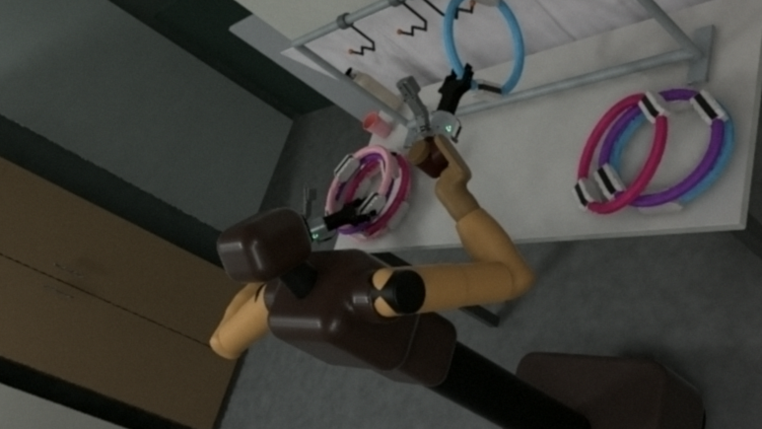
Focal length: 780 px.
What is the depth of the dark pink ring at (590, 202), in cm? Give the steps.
True size ≈ 28.8 cm
Opposite edges: (592, 212), (654, 90)
Size in pixels = √((654 − 592)² + (212 − 90)²) = 137 px
Depth = focal length × true size / size in pixels = 780 × 28.8 / 137 = 164.0 cm
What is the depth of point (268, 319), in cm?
165.7
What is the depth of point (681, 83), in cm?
176.0
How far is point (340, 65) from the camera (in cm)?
274.3
